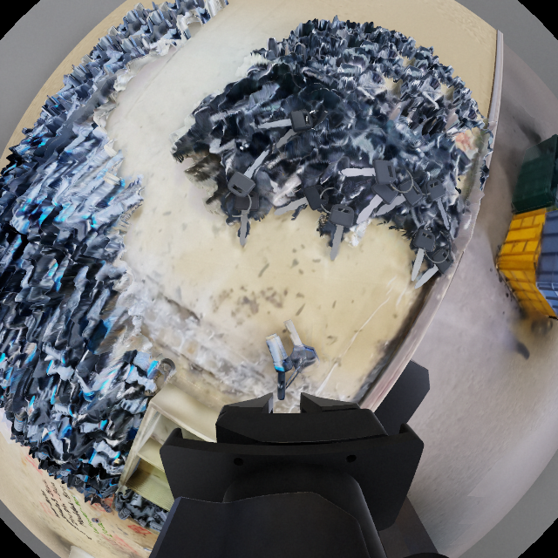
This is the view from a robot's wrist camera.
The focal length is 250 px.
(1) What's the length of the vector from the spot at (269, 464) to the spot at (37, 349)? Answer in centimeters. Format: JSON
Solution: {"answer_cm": 27.4}
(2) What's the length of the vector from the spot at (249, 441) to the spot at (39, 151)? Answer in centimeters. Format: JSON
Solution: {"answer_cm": 38.4}
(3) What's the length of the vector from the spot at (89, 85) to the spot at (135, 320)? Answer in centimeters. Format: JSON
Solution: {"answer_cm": 33.6}
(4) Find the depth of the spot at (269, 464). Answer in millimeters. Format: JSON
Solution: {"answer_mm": 72}
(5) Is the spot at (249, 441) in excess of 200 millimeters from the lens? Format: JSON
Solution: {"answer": false}
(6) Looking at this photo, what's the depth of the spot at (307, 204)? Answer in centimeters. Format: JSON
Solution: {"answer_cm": 21.6}
